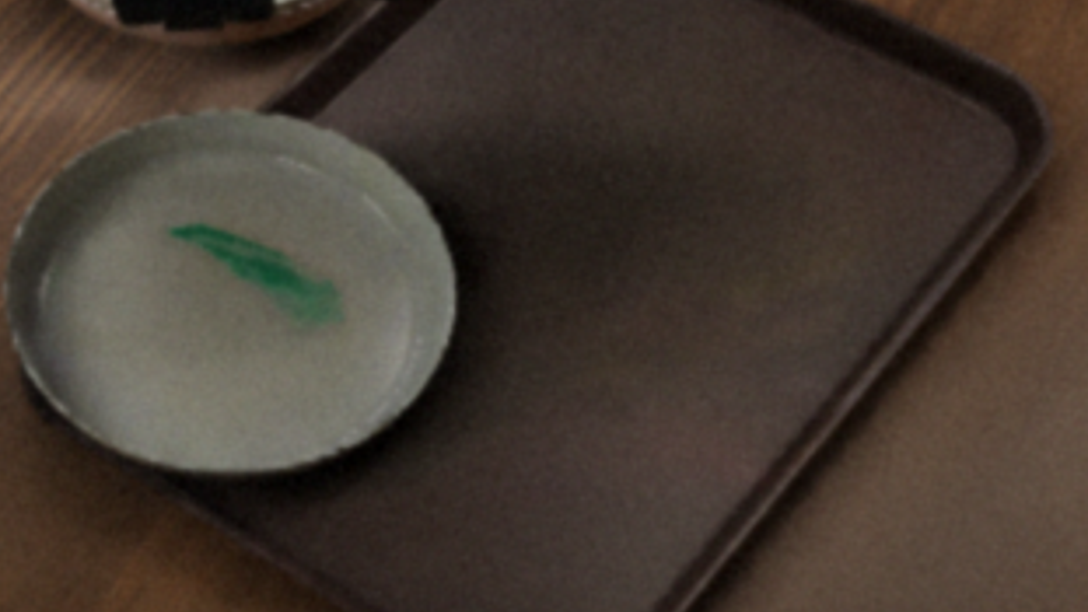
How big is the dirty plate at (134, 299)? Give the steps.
Physical span: about 18.5 cm
Opposite edges: (4, 293), (453, 293)
Span in pixels = 453 - 4 = 449 px
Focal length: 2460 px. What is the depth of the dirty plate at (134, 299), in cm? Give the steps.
Distance = focal length * physical span / span in pixels = 2460 * 18.5 / 449 = 101.4 cm
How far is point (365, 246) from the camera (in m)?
1.048
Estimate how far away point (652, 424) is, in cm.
100.1
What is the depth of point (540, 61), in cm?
113.2
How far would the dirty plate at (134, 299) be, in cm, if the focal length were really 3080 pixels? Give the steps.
Distance = focal length * physical span / span in pixels = 3080 * 18.5 / 449 = 126.9 cm
